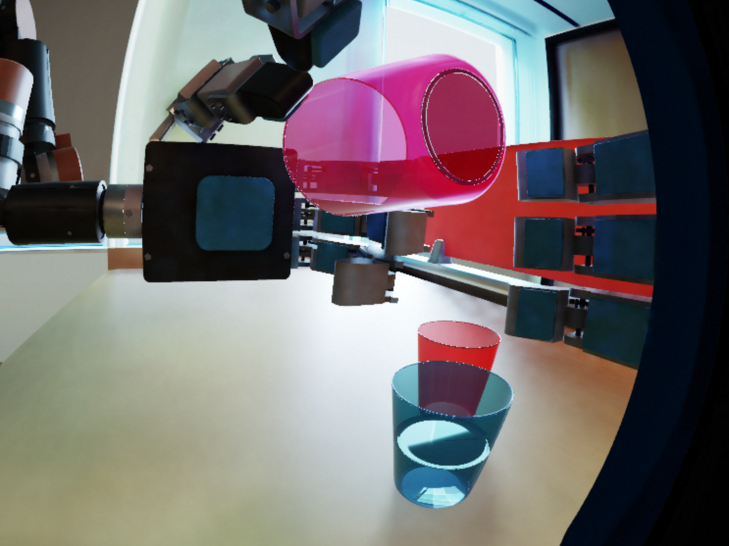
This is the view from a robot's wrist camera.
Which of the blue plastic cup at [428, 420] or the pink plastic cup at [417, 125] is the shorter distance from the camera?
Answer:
pink plastic cup
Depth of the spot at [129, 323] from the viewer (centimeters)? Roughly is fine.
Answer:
49
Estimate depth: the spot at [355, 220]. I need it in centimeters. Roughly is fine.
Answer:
27
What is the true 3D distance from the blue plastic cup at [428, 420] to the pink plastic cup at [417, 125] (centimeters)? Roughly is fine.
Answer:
15
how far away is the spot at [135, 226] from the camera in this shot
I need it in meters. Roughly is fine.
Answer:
0.21
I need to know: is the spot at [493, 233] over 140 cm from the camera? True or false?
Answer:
false
